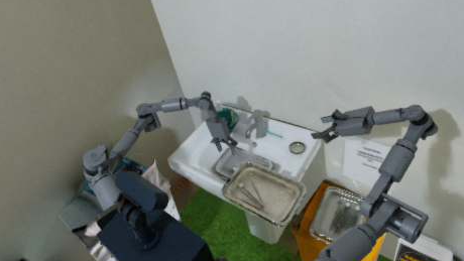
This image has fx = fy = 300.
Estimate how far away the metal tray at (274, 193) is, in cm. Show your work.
Actual size ≈ 25.7 cm
Edge pixels: (235, 179), (292, 207)
Apparent size = √((292 - 235)² + (207 - 179)²) = 64 px
Depth = focal length × actual size / apparent size = 300 × 25.7 / 64 = 120.5 cm
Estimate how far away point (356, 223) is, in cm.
136.7
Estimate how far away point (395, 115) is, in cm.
85.7
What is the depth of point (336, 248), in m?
0.635
